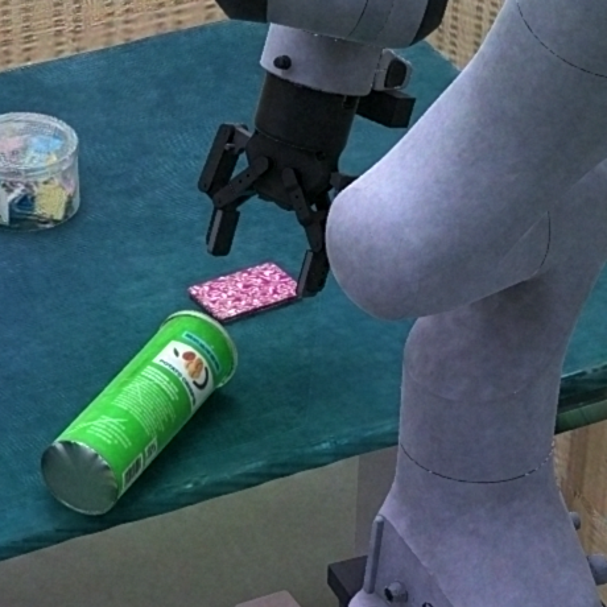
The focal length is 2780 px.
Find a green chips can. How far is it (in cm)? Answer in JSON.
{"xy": [67, 466], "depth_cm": 214.8}
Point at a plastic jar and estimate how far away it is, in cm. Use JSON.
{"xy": [19, 202], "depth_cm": 249.8}
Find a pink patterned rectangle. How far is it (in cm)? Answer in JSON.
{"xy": [264, 276], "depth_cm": 244.2}
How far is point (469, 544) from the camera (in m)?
1.953
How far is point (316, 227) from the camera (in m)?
2.144
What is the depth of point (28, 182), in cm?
248.7
